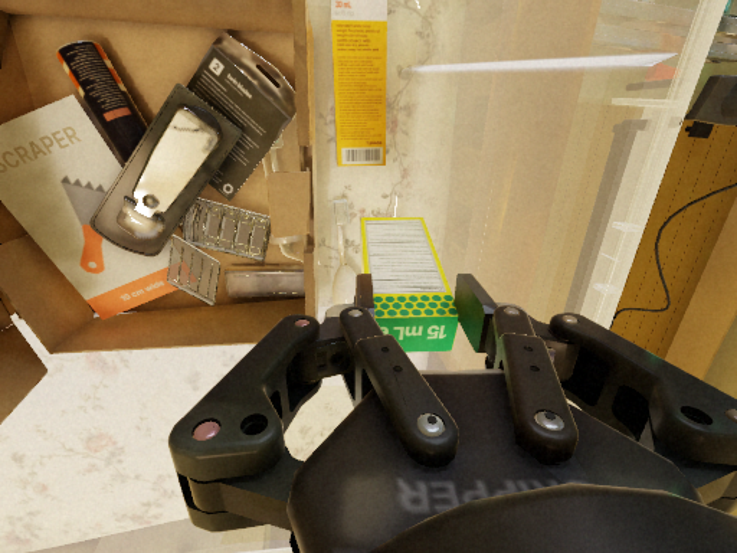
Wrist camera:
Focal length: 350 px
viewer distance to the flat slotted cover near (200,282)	36 cm
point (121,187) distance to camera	31 cm
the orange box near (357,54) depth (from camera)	30 cm
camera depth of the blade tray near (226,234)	36 cm
